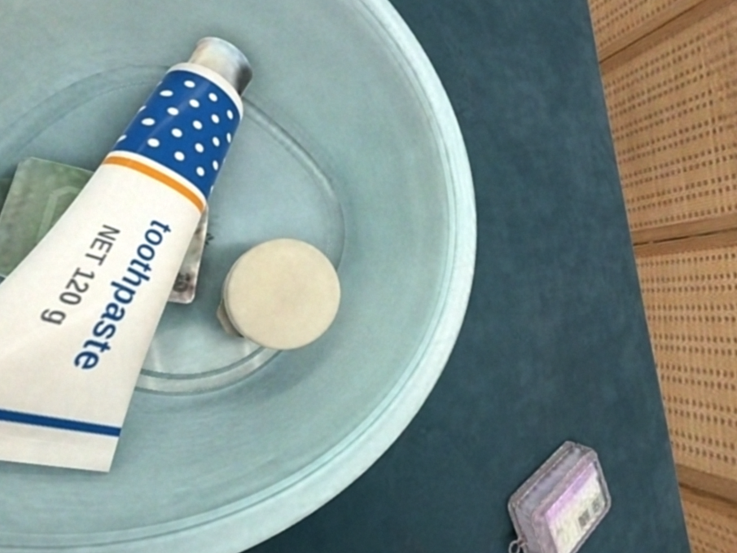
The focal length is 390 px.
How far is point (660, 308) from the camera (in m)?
0.86
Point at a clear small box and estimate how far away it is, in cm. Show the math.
Position in the image: (563, 506)
Opposite edges: (522, 551), (597, 455)
Size in the image = sqrt((597 - 522)^2 + (551 - 455)^2) = 122 px
Real size ≈ 9.9 cm
Depth = focal length * real size / size in the image = 390 * 9.9 / 122 = 31.6 cm
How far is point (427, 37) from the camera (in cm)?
31.1
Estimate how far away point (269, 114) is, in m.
0.24
